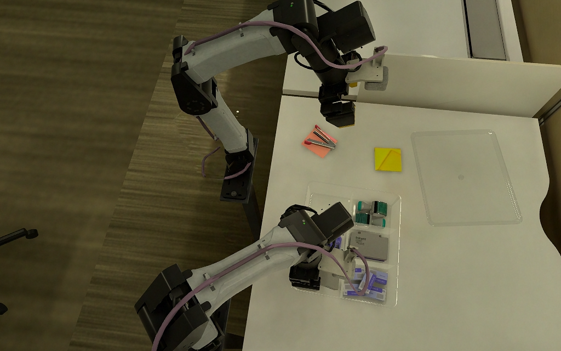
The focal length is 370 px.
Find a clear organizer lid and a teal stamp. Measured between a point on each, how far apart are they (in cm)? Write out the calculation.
Clear organizer lid: at (470, 185), depth ≈ 104.8 cm
Teal stamp: at (381, 210), depth ≈ 99.5 cm
Gap across the image ≈ 28.0 cm
Depth gap = 104.8 - 99.5 = 5.3 cm
Total distance = √(gap across the image² + depth gap²) = √(28.0² + 5.3²) = 28.5 cm
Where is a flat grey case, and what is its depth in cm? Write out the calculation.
Position in the image: (376, 241)
Edges: (349, 242), (387, 248)
Apparent size = √((387 - 349)² + (248 - 242)²) = 38 px
Real size ≈ 9.9 cm
Distance = focal length · real size / apparent size = 370 · 9.9 / 38 = 96.4 cm
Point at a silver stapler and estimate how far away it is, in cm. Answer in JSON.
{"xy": [329, 144], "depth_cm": 110.2}
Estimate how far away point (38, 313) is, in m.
1.744
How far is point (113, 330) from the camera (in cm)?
170.2
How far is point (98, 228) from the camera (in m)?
1.915
